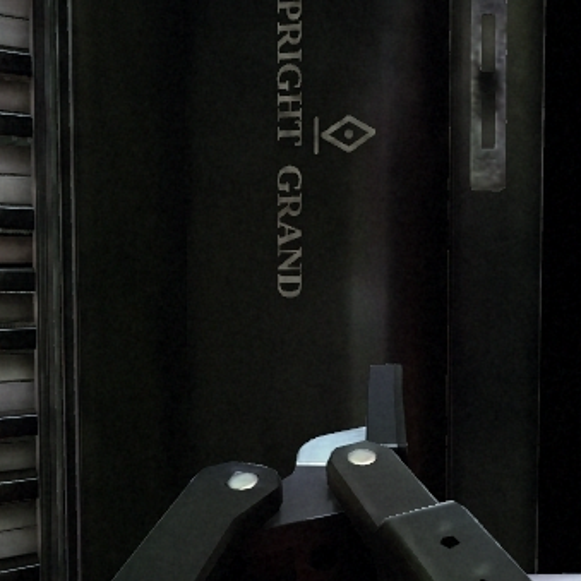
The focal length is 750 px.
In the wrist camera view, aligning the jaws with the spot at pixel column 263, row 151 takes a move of seven centimetres left and four centimetres up.
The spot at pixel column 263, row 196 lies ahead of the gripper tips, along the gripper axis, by eleven centimetres.
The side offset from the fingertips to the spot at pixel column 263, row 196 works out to seven centimetres left.
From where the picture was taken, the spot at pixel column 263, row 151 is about twenty-seven centimetres away.
